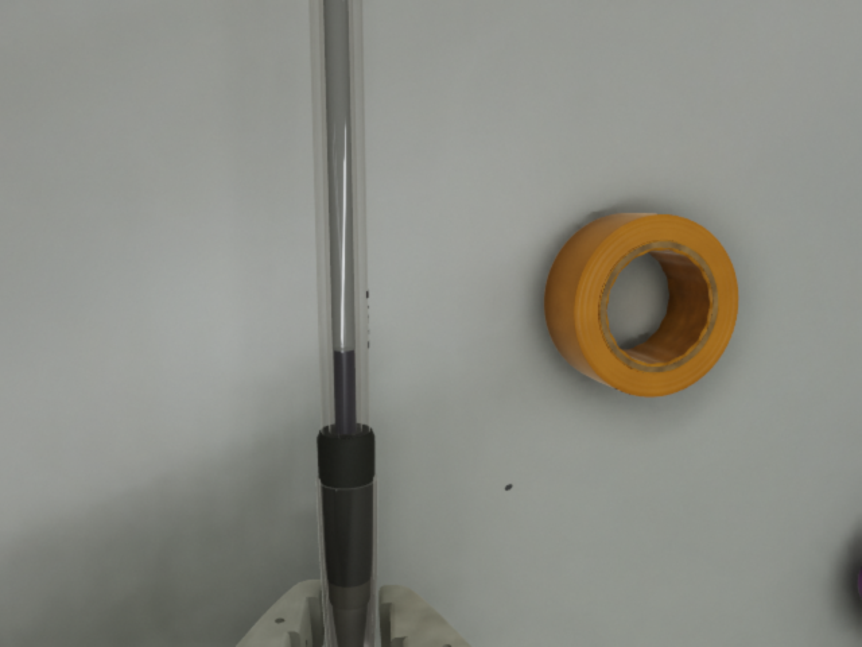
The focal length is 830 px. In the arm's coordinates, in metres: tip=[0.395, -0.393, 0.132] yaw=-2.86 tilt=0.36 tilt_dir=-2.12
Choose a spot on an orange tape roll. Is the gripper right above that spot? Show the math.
Orange tape roll: at (573, 270)
Spot straight below the gripper: (362, 519)
Offset right in the image ≈ 0.046 m
Offset up in the image ≈ 0.059 m
Image right, in the arm's axes = (cos(yaw), sin(yaw)) = (cos(-2.86), sin(-2.86)) = (-0.961, -0.278)
Image up, in the arm's axes = (-sin(yaw), cos(yaw)) = (0.278, -0.961)
Move = offset right × image right + offset up × image up = 0.046 × (-0.961, -0.278) + 0.059 × (0.278, -0.961) = (-0.028, -0.069) m
Target = tip + move = (0.395, -0.393) + (-0.028, -0.069) = (0.367, -0.462) m
Length of the move = √((-0.028)² + (-0.069)²) = 0.074 m
Lined up (within 0.02 m)? 0.074 ≥ 0.02, so no
